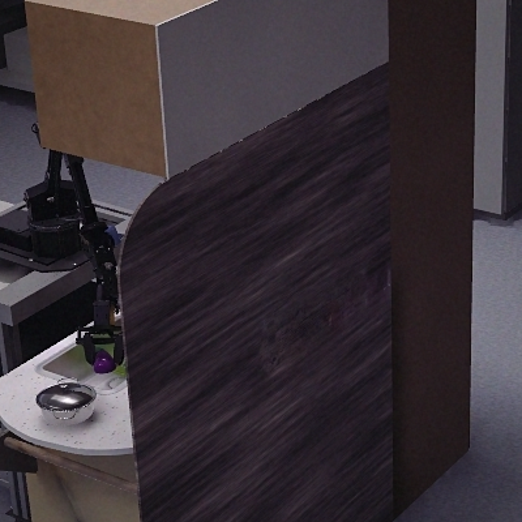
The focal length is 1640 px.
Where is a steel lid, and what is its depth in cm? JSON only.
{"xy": [77, 397], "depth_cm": 267.5}
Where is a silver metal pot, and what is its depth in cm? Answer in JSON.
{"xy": [78, 415], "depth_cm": 267.1}
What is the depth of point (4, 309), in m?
3.02
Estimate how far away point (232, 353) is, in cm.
270.9
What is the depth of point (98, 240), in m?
2.90
